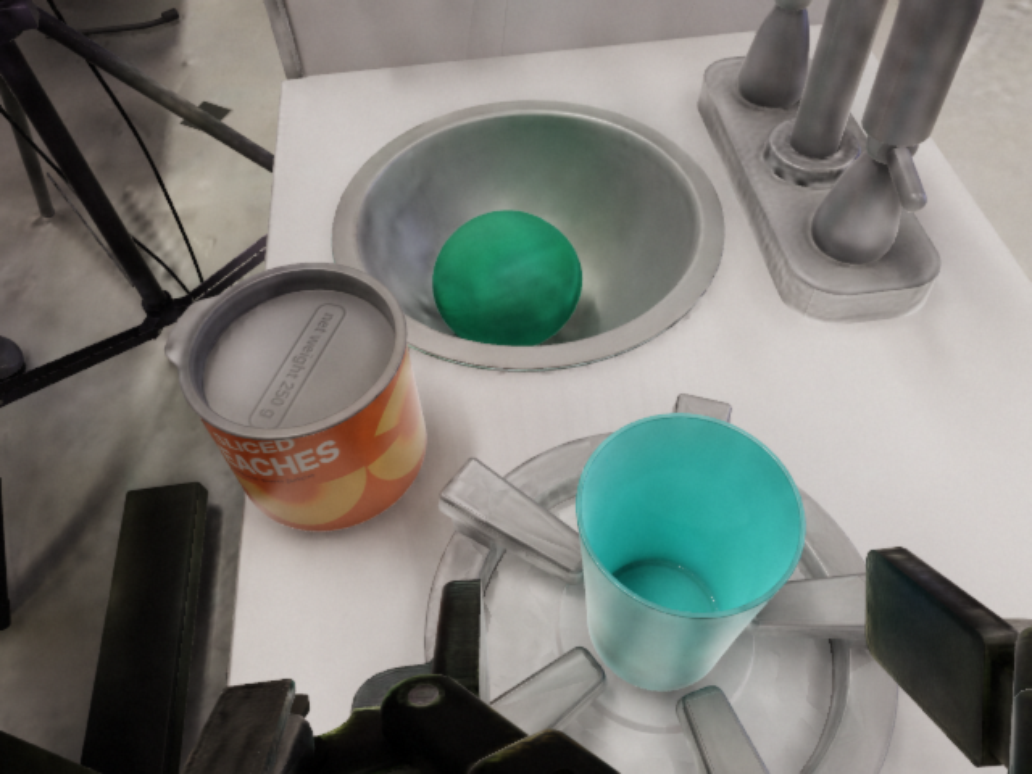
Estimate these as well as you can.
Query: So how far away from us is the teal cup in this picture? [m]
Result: approximately 0.222 meters
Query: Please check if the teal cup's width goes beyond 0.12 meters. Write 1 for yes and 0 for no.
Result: 0
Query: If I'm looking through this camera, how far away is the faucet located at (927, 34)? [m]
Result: approximately 0.202 meters
